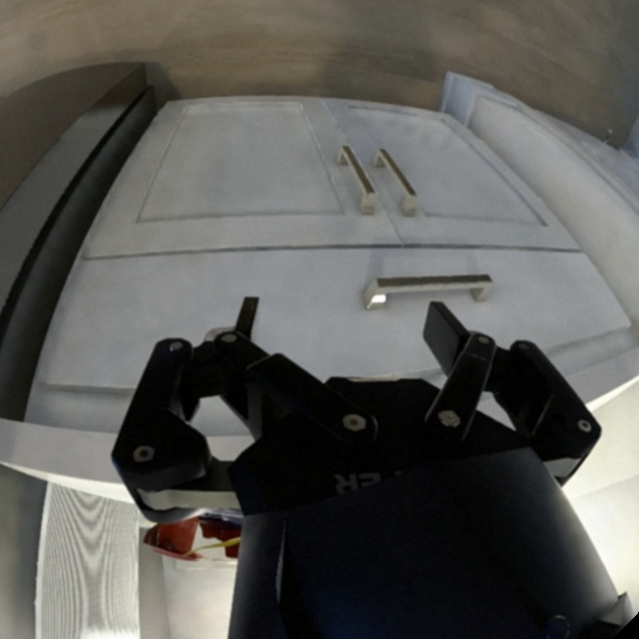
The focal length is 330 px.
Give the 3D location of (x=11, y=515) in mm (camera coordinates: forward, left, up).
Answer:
(171, 281, -199)

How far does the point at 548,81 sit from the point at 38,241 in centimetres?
148.2

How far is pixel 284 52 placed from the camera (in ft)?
2.163

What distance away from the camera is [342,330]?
296 millimetres

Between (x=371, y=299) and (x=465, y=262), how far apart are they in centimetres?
16.1

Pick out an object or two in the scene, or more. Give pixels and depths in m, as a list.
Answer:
- cabinet door (173, 202): 0.386 m

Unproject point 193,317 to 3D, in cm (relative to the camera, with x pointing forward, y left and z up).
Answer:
(28.3, 11.5, 0.1)

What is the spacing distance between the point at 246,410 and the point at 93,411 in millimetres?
217

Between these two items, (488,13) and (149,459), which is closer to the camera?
(149,459)

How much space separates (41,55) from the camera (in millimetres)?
443

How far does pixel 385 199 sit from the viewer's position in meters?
0.434

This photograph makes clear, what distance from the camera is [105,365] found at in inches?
9.46

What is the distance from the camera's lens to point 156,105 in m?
0.705

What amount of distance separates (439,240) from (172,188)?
375mm

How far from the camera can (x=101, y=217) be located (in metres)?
0.347

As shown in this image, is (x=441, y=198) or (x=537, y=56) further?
(x=537, y=56)

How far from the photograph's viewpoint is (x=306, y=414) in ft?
0.261

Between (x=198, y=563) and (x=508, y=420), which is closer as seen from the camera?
(x=508, y=420)
